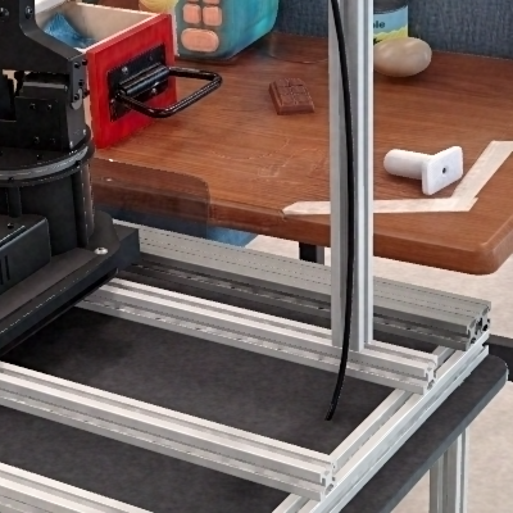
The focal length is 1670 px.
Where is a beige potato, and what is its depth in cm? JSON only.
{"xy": [395, 51], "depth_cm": 149.7}
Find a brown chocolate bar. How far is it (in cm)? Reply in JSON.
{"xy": [284, 91], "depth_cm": 147.2}
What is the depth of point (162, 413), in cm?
98.2
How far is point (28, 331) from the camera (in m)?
1.087
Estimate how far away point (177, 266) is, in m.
1.175
